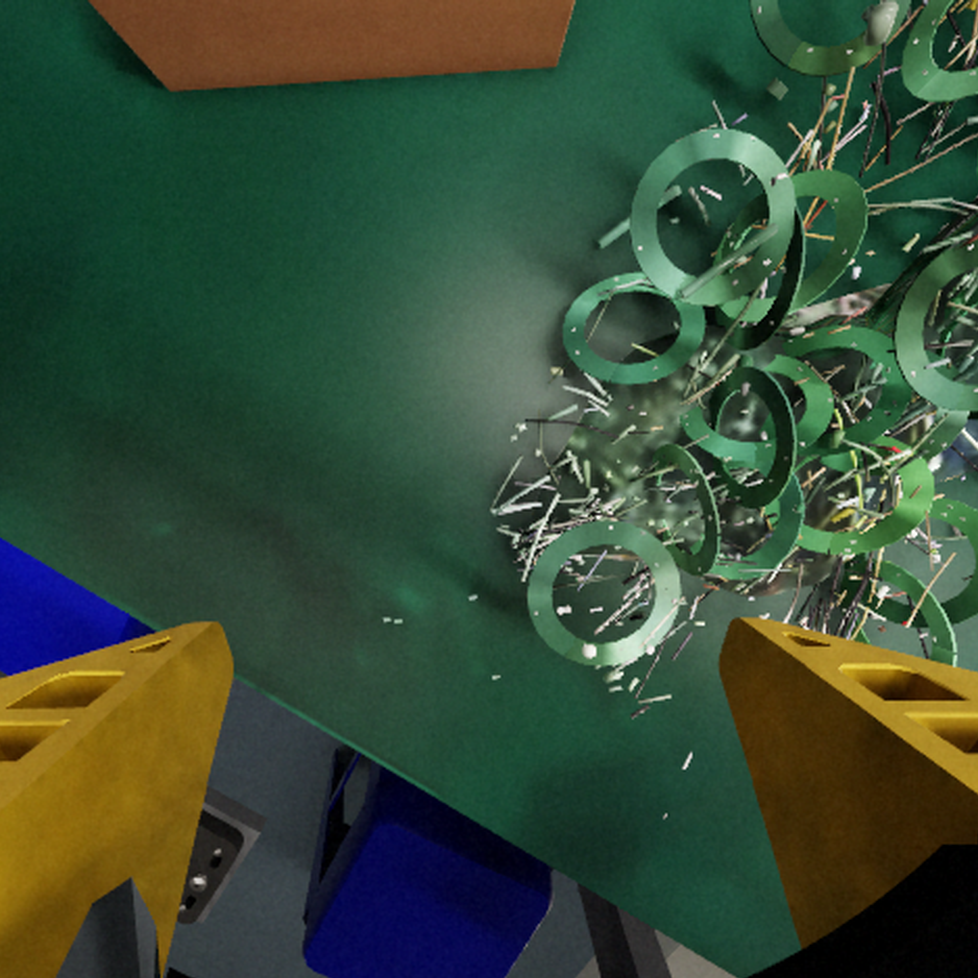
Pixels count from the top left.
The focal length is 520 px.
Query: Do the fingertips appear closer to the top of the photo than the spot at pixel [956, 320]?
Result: No
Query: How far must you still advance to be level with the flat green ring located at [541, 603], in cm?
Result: Roughly 10.1 cm
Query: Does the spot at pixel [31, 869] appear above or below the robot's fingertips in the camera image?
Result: Below
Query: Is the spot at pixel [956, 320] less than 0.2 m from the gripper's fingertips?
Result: No
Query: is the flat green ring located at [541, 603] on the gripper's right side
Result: Yes
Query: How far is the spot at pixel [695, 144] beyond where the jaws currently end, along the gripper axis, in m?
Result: Roughly 0.181 m
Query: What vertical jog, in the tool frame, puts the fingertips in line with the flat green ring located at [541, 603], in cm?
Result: Down 8.4 cm
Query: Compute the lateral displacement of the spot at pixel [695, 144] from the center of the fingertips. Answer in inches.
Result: Right 3.6 in
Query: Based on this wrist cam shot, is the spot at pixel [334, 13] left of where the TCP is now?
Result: Yes
